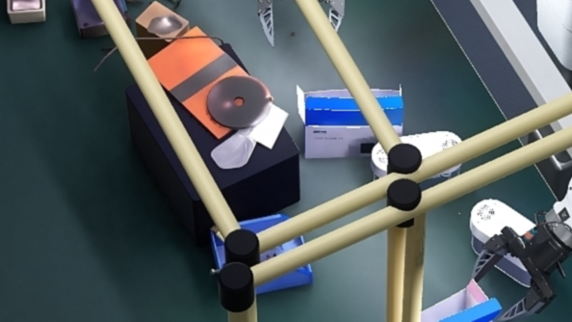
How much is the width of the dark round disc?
0.11 metres

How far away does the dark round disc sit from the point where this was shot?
4.42 metres

